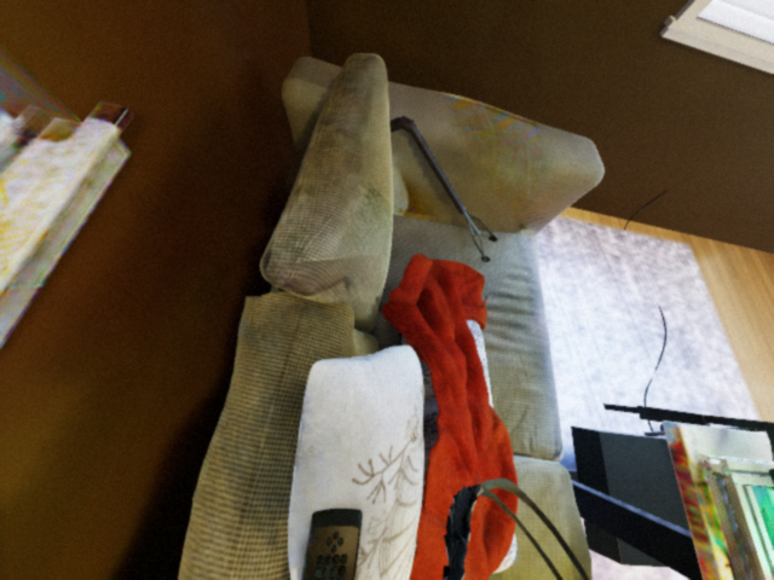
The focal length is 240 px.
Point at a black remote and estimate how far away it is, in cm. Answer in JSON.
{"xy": [335, 556], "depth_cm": 23.4}
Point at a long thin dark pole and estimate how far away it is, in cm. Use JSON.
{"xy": [403, 120], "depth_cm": 61.3}
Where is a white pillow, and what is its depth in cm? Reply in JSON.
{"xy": [350, 423], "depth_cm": 26.2}
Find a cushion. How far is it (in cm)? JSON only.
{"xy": [352, 227], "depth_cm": 39.4}
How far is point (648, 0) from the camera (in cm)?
86.3
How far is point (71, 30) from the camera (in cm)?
30.1
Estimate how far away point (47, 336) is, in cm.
32.9
